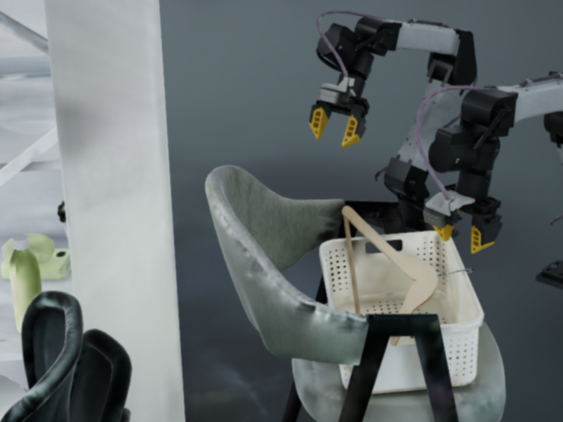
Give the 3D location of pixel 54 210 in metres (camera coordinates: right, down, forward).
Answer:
(-0.617, -0.001, 3.140)

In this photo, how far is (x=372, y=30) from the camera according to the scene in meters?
2.350

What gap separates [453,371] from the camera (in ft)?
6.610

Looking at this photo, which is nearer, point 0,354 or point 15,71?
point 0,354

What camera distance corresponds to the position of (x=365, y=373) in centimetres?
194.7

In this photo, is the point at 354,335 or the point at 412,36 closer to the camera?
the point at 354,335

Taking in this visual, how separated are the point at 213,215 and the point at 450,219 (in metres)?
0.410

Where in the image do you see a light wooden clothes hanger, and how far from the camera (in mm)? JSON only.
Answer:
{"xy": [425, 281], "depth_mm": 2145}

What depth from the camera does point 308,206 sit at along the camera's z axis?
2289 mm

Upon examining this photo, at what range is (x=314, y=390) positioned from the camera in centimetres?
207.9

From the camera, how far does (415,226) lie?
8.488 ft

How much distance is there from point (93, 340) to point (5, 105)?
3.592 feet

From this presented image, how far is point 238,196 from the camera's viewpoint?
84.49 inches

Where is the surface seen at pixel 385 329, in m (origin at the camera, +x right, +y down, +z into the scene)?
(0.172, 0.196, 1.907)

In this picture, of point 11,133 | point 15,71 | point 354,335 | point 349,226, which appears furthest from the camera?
point 15,71

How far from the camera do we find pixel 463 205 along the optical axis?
1.989 metres

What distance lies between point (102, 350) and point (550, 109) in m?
0.910

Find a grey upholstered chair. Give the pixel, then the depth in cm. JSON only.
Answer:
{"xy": [260, 226], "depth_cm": 221.3}

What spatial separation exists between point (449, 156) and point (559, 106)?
0.274m
